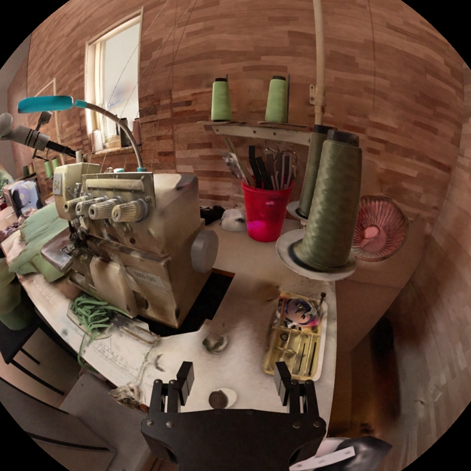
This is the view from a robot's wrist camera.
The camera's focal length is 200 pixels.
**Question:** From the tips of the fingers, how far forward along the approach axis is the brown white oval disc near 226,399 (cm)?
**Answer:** Approx. 6.2 cm.

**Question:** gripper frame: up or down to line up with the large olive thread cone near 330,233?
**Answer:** Shift up.

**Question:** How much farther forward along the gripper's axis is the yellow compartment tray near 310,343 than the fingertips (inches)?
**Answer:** Estimated 4.7 in.

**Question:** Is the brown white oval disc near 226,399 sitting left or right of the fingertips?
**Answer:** Left, no doubt.

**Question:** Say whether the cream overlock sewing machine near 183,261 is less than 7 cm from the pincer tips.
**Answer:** No

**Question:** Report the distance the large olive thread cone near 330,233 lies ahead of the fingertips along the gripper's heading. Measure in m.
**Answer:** That'd be 0.094 m.

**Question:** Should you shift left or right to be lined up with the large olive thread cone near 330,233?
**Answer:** Confirmed: right.

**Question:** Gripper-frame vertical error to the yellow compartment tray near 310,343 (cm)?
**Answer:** It's 4.6 cm down in the gripper's frame.

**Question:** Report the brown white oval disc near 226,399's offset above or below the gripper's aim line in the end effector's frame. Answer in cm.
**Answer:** It's 9.2 cm down.

